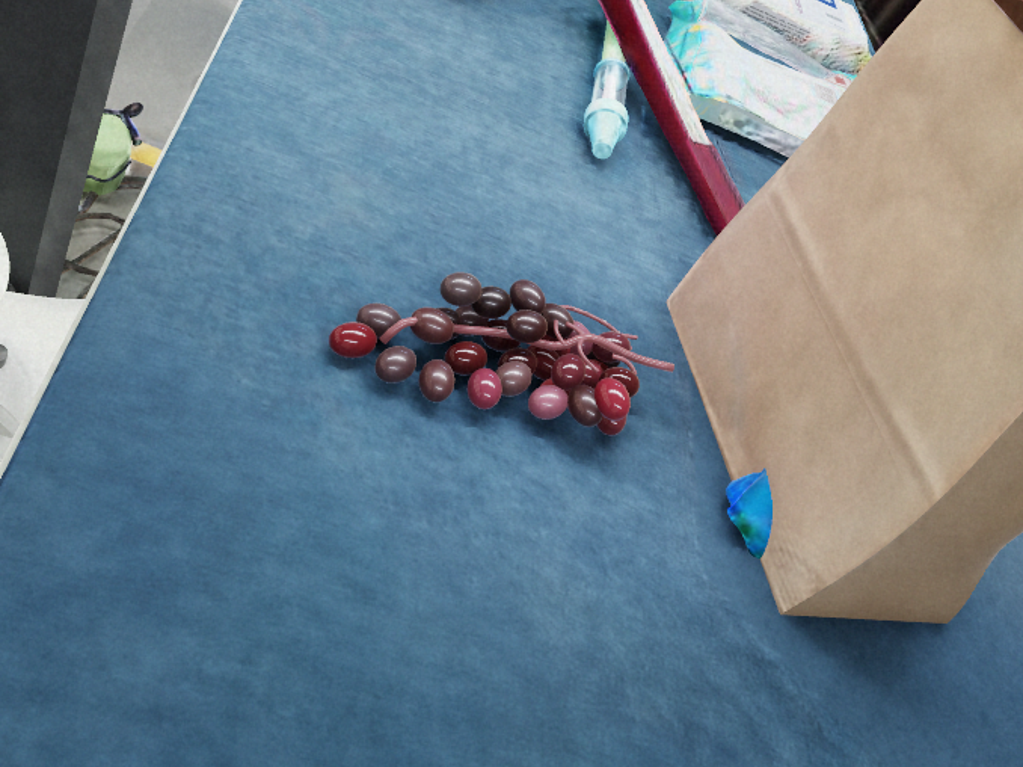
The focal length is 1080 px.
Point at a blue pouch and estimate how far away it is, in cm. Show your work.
Location: (758, 502)
Edges: (745, 475), (757, 556)
Size in the image = √((757 − 745)² + (556 − 475)²) = 82 px
Actual size ≈ 4.1 cm
Depth = focal length × actual size / size in the image = 1080 × 4.1 / 82 = 54.0 cm
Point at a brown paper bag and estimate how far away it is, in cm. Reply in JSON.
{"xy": [969, 171], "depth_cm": 47.8}
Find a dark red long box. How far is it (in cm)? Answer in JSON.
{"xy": [629, 26], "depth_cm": 80.6}
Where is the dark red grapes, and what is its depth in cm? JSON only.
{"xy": [581, 364], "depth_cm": 53.3}
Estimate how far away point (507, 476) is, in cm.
50.3
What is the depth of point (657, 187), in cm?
74.8
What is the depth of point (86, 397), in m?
0.43
